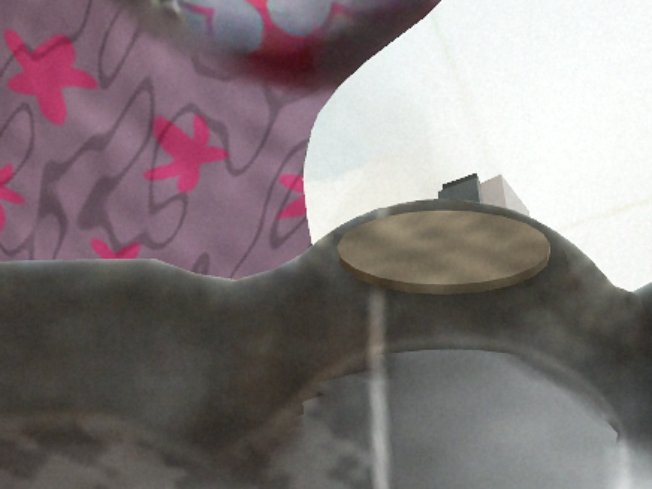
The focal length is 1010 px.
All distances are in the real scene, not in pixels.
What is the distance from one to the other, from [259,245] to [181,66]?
0.115 metres

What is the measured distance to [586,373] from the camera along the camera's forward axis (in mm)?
61

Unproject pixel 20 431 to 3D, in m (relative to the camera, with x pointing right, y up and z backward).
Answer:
(-0.019, -0.012, -0.065)

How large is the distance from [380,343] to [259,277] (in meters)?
0.014

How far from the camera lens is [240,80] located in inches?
19.81

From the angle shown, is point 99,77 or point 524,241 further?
point 99,77

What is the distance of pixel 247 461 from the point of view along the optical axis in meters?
0.065

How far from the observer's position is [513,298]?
6.2 cm

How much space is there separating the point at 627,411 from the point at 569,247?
1.2 centimetres

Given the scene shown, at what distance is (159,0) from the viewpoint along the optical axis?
19.08 inches

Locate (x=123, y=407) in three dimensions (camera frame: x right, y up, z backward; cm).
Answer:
(-1.3, -1.0, -6.5)

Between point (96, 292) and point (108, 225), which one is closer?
point (96, 292)

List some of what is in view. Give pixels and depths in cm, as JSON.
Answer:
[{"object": "ball peen hammer", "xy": [96, 422], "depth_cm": 6.4}]

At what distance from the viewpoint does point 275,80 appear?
1.661ft

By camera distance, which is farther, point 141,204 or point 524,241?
point 141,204

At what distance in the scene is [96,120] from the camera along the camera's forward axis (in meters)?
0.514

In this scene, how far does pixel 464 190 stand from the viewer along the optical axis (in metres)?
1.009
